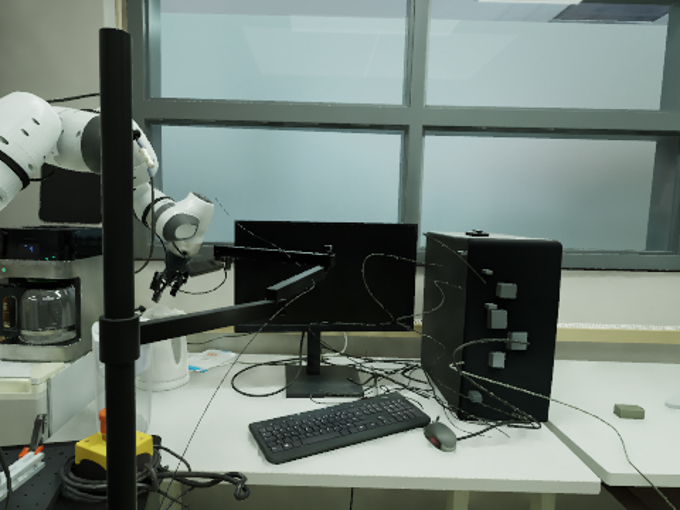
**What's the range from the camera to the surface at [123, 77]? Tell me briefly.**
The camera is 0.5 m from the surface at [123, 77].

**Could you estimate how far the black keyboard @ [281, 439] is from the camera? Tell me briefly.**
1.0 m.

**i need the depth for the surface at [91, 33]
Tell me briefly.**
1.4 m.

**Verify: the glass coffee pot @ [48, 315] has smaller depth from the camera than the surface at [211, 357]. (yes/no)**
Yes

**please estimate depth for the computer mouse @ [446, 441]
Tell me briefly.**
Roughly 1.1 m from the viewpoint.

